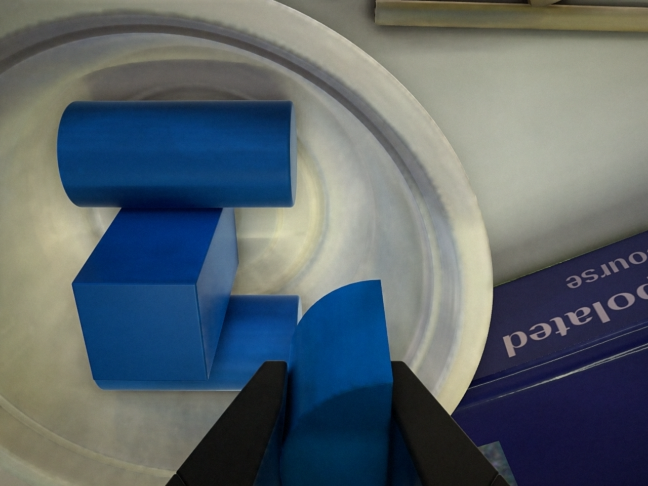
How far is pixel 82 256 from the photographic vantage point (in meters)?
0.223

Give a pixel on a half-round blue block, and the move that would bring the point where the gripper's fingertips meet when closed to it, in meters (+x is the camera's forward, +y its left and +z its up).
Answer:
(346, 342), offset (-0.014, -0.003, 0.010)

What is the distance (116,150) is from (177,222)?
0.025 m

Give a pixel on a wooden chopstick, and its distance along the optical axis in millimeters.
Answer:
(624, 19), 183 millimeters

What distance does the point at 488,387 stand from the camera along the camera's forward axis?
0.638 ft

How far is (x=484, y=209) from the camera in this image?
0.216 metres

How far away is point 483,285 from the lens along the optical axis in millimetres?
158

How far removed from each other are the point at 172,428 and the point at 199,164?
0.298 ft

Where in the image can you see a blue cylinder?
(108, 138)

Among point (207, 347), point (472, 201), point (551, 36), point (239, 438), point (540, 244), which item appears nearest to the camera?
point (239, 438)

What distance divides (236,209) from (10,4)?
9.4cm

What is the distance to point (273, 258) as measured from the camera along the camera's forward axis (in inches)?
8.72

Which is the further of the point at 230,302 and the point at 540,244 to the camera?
the point at 540,244

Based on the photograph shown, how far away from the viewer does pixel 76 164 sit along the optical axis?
6.83 inches

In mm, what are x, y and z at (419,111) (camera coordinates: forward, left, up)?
(139, -20, 27)

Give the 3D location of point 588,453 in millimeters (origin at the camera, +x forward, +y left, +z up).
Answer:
(206, -81, -64)

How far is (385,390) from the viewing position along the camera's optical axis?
0.100 metres

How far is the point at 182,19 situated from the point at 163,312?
67mm

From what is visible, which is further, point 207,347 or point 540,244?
point 540,244

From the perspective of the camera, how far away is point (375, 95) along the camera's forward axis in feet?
0.451
